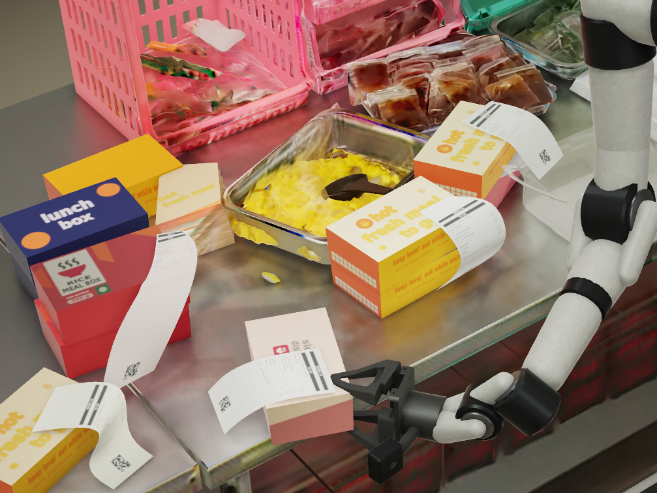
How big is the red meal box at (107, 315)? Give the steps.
Physical size ≈ 17.8 cm
Opposite edges: (57, 332), (190, 289)
Apparent size = √((190 - 57)² + (332 - 289)²) = 140 px
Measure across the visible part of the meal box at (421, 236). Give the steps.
Physical size ≈ 21.4 cm
Opposite edges: (352, 274), (487, 201)
Apparent size = √((487 - 352)² + (274 - 201)²) = 153 px
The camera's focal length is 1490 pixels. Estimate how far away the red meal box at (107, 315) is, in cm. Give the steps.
Depth = focal length · physical size / apparent size = 1490 · 17.8 / 140 = 189.4 cm
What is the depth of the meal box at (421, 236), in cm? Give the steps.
Depth = focal length · physical size / apparent size = 1490 · 21.4 / 153 = 208.4 cm
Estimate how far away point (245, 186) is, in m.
2.209
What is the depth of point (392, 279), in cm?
201.5
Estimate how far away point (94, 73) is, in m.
2.422
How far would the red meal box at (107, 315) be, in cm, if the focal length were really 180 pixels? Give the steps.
Depth = focal length · physical size / apparent size = 180 · 17.8 / 140 = 22.9 cm
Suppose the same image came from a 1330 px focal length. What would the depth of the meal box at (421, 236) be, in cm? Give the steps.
Depth = focal length · physical size / apparent size = 1330 · 21.4 / 153 = 186.0 cm
